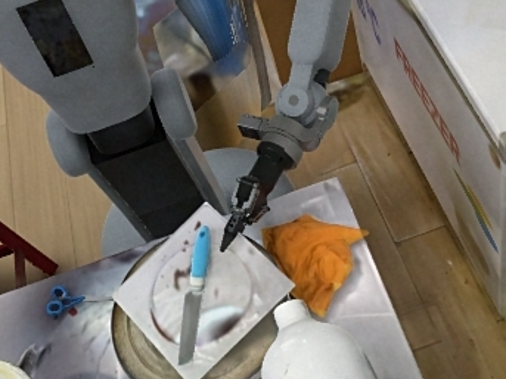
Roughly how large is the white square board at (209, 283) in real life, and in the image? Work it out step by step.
True size ≈ 21.8 cm
Opposite edges: (151, 341), (251, 243)
Apparent size = sqrt((251 - 151)^2 + (341 - 243)^2) = 140 px
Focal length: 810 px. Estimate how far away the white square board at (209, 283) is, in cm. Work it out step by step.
Depth = focal length * true size / apparent size = 810 * 21.8 / 140 = 126.1 cm
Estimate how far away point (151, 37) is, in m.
3.010
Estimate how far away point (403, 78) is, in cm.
208.4
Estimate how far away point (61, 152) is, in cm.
152.8
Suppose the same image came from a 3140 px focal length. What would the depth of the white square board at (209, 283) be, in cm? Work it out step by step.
Depth = focal length * true size / apparent size = 3140 * 21.8 / 140 = 488.9 cm
